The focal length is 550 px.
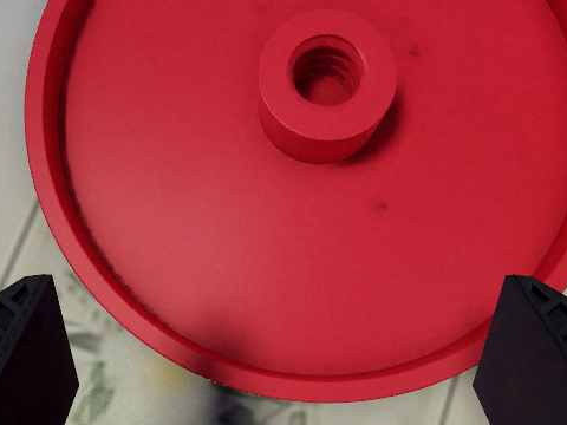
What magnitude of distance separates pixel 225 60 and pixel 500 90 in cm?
9.8

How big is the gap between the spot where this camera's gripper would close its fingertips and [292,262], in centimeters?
7.9

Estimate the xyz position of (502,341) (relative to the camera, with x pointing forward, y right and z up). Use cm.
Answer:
(9.4, 3.7, -2.2)

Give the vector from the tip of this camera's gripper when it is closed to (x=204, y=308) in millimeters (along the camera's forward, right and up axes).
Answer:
(76, -25, -15)

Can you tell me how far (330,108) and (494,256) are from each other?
0.077m

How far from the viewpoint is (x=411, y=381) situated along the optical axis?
0.168m

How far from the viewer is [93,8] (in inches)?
7.77

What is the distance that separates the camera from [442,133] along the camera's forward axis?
19.5 centimetres

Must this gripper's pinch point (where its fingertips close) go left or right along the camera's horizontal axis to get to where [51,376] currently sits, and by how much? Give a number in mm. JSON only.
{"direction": "left", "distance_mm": 37}

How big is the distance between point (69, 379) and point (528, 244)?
0.154 metres

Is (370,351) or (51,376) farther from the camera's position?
(370,351)

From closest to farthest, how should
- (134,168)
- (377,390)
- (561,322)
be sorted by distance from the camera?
1. (561,322)
2. (377,390)
3. (134,168)

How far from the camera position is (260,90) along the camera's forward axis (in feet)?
0.541

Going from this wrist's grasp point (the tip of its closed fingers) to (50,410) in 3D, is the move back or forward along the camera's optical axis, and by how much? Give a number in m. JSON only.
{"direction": "back", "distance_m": 0.017}

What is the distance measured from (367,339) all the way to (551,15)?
0.134m

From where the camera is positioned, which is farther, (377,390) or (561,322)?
(377,390)

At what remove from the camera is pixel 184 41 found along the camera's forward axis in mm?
197

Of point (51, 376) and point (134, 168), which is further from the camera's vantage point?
point (134, 168)

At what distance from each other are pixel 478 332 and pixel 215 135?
10.9 centimetres

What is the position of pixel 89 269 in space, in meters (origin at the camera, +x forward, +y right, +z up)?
(0.170, -0.061, -0.018)

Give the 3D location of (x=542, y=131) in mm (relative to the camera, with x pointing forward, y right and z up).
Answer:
(196, 90, 28)

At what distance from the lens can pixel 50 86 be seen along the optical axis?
0.184 metres

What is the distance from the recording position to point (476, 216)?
19.1 cm

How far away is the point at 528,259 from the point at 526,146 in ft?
0.128

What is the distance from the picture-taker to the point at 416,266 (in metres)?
0.187

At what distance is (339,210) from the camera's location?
18.9 centimetres

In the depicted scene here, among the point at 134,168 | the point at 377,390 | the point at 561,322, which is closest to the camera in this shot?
the point at 561,322
